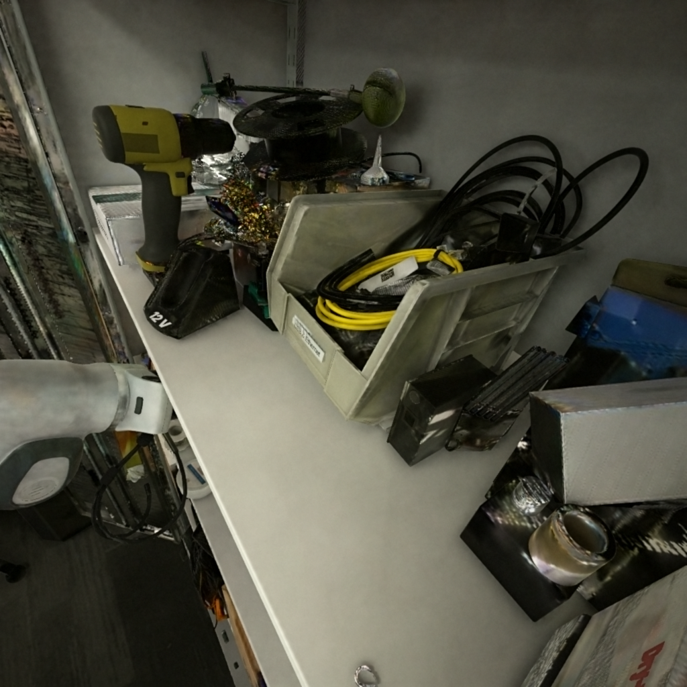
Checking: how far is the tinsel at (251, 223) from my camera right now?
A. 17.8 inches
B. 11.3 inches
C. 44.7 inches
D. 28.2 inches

A

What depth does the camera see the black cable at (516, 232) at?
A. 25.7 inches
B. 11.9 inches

B

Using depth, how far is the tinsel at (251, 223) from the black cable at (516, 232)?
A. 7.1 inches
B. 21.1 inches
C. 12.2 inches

C

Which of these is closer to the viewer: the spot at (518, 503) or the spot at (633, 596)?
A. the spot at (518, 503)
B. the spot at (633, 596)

B

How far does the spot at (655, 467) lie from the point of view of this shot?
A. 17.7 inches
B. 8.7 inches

B

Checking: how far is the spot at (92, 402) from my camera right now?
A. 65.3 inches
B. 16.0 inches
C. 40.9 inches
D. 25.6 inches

B

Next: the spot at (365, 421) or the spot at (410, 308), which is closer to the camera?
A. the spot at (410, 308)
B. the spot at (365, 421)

A

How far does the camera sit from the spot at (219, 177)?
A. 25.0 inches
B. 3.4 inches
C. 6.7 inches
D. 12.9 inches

A

